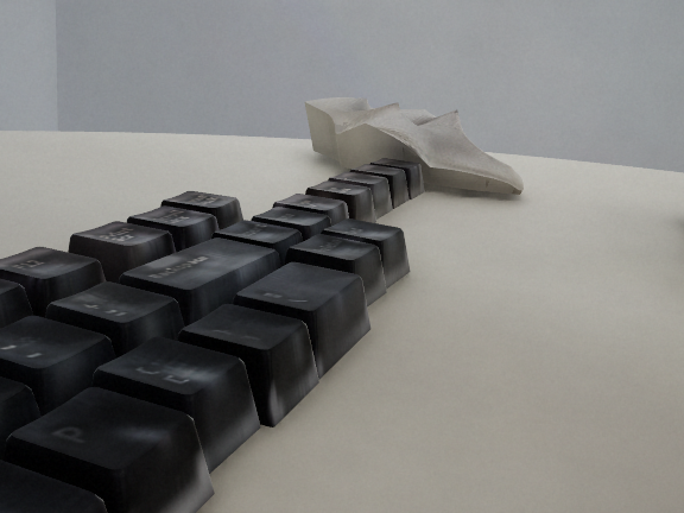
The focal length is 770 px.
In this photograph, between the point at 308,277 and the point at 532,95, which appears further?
the point at 532,95

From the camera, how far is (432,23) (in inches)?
64.40

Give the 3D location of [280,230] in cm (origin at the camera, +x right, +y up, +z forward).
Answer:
(-1.4, 0.6, 17.9)

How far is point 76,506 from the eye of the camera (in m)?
0.07

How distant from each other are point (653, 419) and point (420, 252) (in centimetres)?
9.5

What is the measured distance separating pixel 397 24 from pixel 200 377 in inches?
64.80

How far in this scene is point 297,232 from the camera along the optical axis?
7.05 inches

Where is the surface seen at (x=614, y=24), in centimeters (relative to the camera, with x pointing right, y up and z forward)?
(53.2, 45.3, 152.0)

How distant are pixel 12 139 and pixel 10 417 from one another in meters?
0.27

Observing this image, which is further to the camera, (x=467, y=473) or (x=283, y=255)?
(x=283, y=255)

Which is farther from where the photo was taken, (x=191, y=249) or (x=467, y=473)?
(x=191, y=249)

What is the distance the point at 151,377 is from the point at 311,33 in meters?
1.71

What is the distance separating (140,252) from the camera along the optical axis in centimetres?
16.1

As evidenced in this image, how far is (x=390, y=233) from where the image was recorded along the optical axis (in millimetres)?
186

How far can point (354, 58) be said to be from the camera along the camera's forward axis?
1711mm

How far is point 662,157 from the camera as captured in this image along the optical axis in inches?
60.95

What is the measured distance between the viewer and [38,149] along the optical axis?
317 millimetres
